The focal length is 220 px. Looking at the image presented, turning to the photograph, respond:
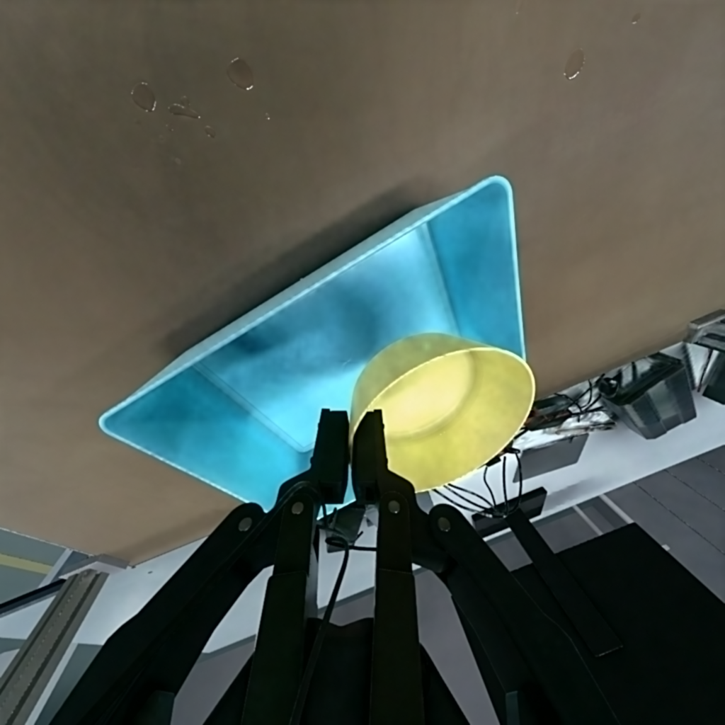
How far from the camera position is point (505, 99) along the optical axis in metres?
0.20

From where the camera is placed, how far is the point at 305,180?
19.5 cm

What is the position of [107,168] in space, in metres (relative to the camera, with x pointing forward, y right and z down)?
(0.168, -0.191, -0.145)

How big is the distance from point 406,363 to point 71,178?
28.1cm

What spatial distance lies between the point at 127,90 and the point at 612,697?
3.605 ft

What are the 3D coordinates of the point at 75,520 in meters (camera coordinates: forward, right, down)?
(0.346, -0.442, 0.243)

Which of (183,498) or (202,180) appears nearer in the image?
(202,180)

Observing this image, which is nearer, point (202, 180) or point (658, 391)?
point (202, 180)

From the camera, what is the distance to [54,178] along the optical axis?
0.543 ft

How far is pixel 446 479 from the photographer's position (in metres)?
0.17

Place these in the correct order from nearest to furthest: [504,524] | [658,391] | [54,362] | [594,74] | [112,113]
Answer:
[112,113] → [594,74] → [54,362] → [658,391] → [504,524]

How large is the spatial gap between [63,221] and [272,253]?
15.4 centimetres

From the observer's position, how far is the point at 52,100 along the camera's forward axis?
148mm

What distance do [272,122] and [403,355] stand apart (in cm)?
21.0

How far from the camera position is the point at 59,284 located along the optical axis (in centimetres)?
19.7

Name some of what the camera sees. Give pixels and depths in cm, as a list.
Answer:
- yellow bowl (477, 410): 17.8 cm

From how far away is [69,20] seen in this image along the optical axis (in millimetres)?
135

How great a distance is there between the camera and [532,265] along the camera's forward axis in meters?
0.28
